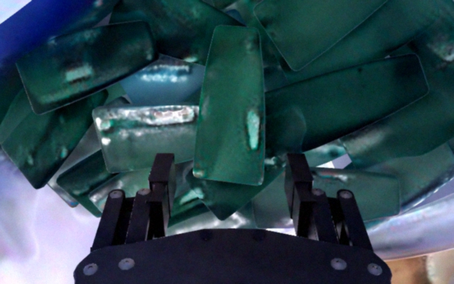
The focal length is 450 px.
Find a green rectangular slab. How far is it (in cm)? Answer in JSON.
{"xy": [233, 56], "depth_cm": 21.3}
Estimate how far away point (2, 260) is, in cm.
31.2
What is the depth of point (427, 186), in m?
0.234
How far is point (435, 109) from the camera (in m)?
0.224
